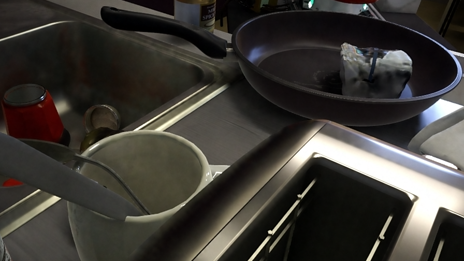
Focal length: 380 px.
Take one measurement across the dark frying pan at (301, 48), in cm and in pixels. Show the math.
True size: about 48.5 cm
Edge pixels: (106, 23), (453, 89)
Size in pixels = sqrt((453 - 106)^2 + (89 - 23)^2) = 353 px
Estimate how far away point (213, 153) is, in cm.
44.1
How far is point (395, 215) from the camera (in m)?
0.145
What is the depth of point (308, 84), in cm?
56.5
